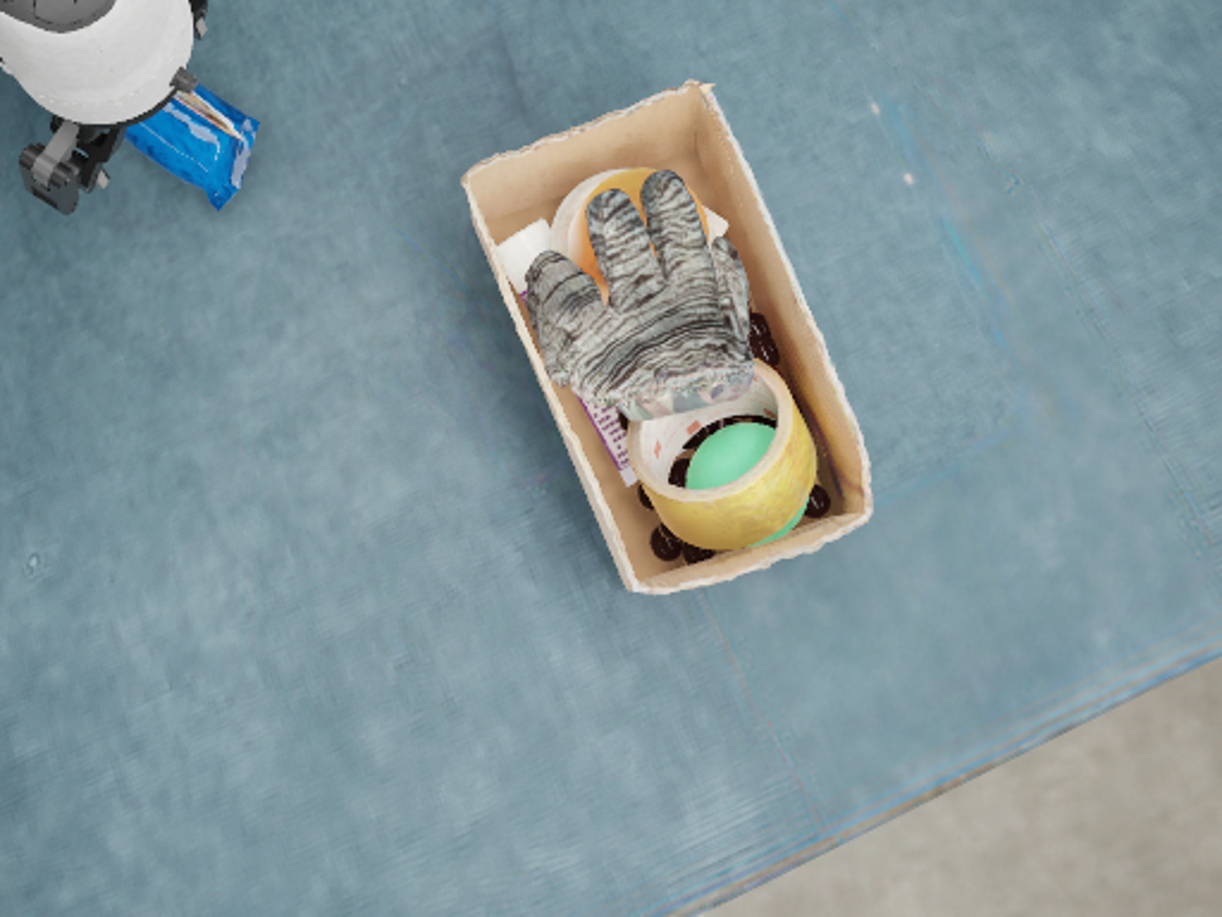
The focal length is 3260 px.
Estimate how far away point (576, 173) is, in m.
1.717
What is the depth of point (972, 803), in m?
2.513
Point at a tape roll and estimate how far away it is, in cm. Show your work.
Pixel: (686, 512)
Opposite edges: (651, 503), (805, 425)
Span in pixels = sqrt((805 - 651)**2 + (503 - 425)**2) = 173 px
Physical span ~ 8.8 cm
Distance from the camera = focal length * physical span / span in pixels = 3260 * 8.8 / 173 = 165.8 cm
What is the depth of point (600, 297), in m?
1.690
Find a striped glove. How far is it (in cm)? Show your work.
Pixel: (693, 347)
Opposite edges: (607, 191), (671, 415)
Span in pixels = sqrt((671 - 607)**2 + (415 - 191)**2) = 233 px
Physical span ~ 11.8 cm
Distance from the camera = focal length * physical span / span in pixels = 3260 * 11.8 / 233 = 165.1 cm
